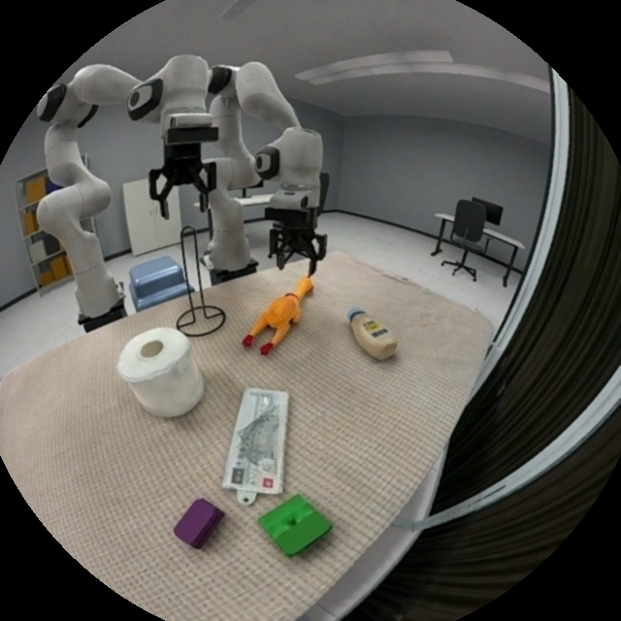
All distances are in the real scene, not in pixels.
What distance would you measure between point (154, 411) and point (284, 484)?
23.4 centimetres

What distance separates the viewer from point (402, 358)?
473 millimetres

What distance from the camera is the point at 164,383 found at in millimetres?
282

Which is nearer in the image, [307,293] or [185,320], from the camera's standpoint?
[185,320]

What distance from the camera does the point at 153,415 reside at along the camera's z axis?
0.308 meters

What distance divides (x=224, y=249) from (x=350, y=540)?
81.7 cm

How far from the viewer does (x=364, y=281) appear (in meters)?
0.783

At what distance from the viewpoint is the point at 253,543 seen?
0.175 m

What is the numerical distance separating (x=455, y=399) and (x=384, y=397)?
0.150 m

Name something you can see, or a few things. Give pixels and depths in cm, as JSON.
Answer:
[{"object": "purple toy block", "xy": [204, 516], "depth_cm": 17.3}, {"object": "orange rubber chicken", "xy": [273, 315], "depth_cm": 51.1}, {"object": "cream mayonnaise bottle", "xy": [370, 336], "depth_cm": 47.1}, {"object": "white paper towel roll", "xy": [176, 391], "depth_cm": 30.3}, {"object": "green toy block", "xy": [300, 528], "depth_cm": 17.9}]

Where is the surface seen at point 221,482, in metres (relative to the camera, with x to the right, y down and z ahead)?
(-0.118, 0.229, 0.241)

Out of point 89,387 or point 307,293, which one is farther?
point 307,293

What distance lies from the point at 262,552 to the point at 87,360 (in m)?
0.536

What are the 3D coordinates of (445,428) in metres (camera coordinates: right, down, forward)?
(0.231, 0.201, 0.323)

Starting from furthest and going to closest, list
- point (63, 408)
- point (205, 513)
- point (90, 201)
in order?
point (90, 201)
point (63, 408)
point (205, 513)

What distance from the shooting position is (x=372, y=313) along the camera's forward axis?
2.019 feet

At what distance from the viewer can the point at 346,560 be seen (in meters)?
0.162

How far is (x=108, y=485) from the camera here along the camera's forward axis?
182 millimetres
